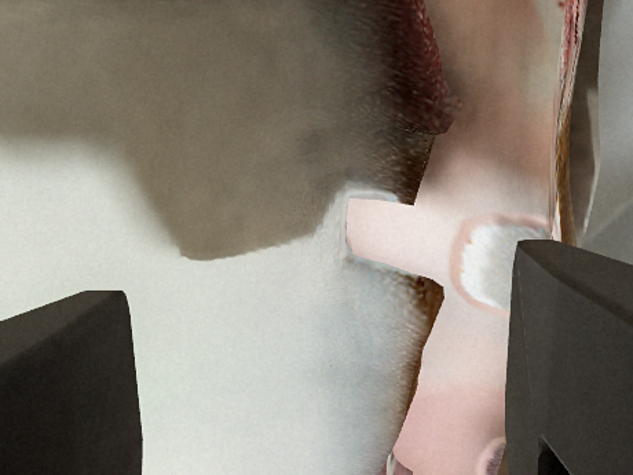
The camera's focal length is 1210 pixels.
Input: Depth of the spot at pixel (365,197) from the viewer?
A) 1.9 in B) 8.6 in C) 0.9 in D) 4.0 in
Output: D)
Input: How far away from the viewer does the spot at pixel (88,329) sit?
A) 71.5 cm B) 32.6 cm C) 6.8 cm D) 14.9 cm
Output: C)
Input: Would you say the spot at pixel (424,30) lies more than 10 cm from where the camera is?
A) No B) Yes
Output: A)
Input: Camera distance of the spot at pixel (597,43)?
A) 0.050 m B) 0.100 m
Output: B)
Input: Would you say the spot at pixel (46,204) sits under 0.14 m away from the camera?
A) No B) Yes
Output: B)
